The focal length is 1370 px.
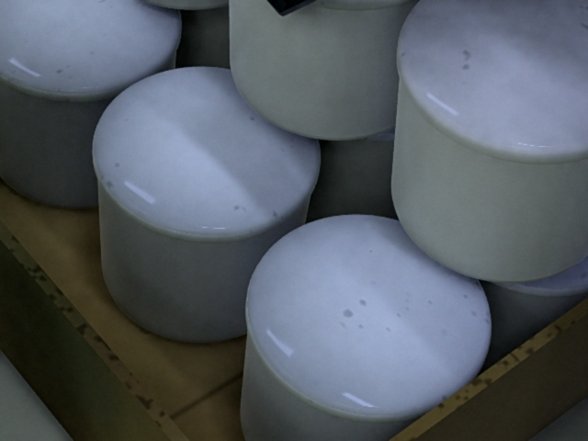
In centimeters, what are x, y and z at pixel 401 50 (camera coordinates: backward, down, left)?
(-48.1, -6.0, -3.8)

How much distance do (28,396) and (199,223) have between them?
0.373 feet

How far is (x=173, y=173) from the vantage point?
0.54 m

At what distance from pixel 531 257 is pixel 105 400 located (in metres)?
0.17

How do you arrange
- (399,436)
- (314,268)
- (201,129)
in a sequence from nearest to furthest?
(399,436), (314,268), (201,129)

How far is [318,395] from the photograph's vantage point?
486mm

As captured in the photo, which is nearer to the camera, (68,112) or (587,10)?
(587,10)

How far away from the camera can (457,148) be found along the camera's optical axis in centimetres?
46.7

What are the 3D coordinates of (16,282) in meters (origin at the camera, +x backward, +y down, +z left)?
(-0.522, 0.024, 0.106)

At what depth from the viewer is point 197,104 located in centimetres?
56.1

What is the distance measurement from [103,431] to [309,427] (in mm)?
81

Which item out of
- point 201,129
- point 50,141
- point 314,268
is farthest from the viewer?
point 50,141

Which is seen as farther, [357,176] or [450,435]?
[357,176]

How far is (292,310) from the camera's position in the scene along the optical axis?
1.650ft

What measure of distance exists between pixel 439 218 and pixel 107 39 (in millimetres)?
173

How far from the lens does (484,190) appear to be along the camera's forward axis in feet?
1.56

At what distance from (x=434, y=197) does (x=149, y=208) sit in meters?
0.11

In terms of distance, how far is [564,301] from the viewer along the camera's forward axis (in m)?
0.54

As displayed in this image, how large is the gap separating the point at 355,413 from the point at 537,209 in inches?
3.80

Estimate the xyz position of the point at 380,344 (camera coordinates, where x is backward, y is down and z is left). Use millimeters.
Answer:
(-495, 45, -31)

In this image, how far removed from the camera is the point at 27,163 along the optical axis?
611 millimetres

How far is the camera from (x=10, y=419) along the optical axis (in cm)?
56.6

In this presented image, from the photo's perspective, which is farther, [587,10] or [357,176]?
[357,176]
